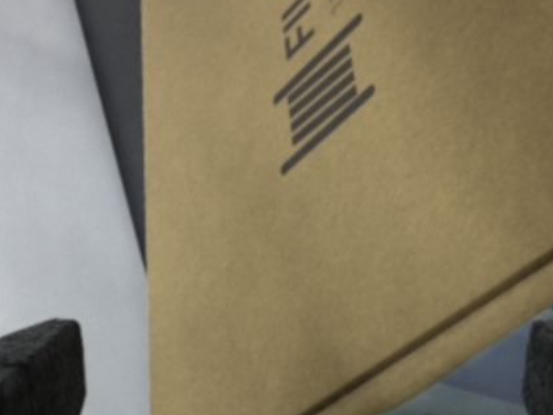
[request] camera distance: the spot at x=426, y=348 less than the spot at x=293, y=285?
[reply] yes
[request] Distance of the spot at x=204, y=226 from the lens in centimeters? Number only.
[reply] 26.1
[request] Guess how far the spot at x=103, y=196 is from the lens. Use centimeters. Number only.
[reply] 46.1
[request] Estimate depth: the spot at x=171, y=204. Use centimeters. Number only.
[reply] 27.8
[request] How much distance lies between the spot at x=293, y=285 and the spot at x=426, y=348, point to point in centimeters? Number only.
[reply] 4.2
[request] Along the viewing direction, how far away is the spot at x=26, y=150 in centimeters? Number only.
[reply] 45.6
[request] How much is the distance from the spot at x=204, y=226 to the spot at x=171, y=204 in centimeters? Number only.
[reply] 2.0
